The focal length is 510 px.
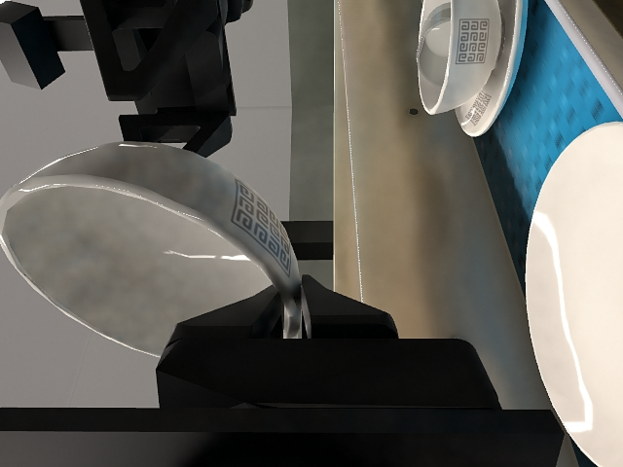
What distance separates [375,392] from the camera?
101 millimetres

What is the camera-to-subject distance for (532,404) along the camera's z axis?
317mm

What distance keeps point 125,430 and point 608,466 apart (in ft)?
0.742

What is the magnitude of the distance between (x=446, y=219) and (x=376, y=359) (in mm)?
325

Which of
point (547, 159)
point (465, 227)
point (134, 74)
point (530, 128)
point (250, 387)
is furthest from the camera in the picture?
point (465, 227)

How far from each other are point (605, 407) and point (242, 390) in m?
0.218

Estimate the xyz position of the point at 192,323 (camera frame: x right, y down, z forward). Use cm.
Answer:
(-2.8, 2.1, 12.1)

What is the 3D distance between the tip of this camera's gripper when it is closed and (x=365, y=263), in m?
0.204

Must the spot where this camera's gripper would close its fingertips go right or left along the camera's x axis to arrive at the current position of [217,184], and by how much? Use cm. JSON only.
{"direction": "left", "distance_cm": 2.3}

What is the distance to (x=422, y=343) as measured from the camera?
113 mm

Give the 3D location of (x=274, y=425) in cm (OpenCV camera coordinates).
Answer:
(-0.7, 3.4, 9.0)

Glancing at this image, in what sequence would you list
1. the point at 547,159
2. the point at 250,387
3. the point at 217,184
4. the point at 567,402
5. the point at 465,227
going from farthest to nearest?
the point at 465,227 > the point at 547,159 > the point at 567,402 > the point at 217,184 > the point at 250,387

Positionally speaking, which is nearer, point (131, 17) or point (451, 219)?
point (131, 17)

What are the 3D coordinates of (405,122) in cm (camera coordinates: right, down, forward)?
(9.2, -10.9, 50.1)

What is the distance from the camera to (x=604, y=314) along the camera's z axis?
255 millimetres

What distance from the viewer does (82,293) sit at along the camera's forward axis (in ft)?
0.728

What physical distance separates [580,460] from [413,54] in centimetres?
43.9

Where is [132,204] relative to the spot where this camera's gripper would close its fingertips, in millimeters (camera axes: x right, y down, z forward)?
(-68, -35, 20)

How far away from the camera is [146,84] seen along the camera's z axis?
0.733 ft

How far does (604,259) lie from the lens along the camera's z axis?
255 millimetres

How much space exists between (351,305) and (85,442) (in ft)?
0.218

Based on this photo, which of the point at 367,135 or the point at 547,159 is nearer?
the point at 547,159

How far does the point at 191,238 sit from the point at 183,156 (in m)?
0.068

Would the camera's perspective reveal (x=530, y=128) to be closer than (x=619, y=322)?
No

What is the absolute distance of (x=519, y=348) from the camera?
341mm

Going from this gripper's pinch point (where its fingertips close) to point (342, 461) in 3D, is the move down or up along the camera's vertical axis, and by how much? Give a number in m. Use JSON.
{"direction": "down", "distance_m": 0.018}

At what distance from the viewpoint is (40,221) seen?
19.5 centimetres
